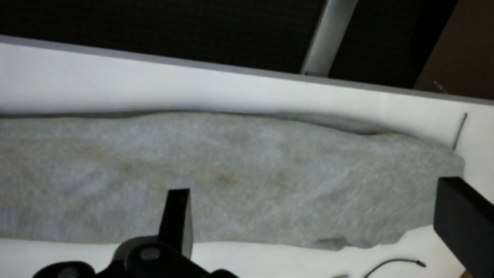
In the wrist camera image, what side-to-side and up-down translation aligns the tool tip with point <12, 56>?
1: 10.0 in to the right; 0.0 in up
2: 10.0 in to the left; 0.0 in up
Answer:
2: 10.0 in to the left; 0.0 in up
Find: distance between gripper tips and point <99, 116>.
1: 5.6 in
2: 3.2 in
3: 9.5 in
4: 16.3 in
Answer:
4: 16.3 in
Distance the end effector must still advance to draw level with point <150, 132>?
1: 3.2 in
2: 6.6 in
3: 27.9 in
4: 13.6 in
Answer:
4: 13.6 in
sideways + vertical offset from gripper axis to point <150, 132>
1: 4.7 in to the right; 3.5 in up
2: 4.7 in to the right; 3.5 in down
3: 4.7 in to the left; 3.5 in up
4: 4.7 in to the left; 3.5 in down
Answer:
4: 4.7 in to the left; 3.5 in down
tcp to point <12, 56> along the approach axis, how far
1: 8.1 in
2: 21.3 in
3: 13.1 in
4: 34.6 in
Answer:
3: 13.1 in
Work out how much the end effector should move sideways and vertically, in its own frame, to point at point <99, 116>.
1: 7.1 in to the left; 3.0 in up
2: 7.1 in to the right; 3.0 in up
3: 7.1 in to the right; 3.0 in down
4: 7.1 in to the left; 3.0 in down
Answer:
4: 7.1 in to the left; 3.0 in down
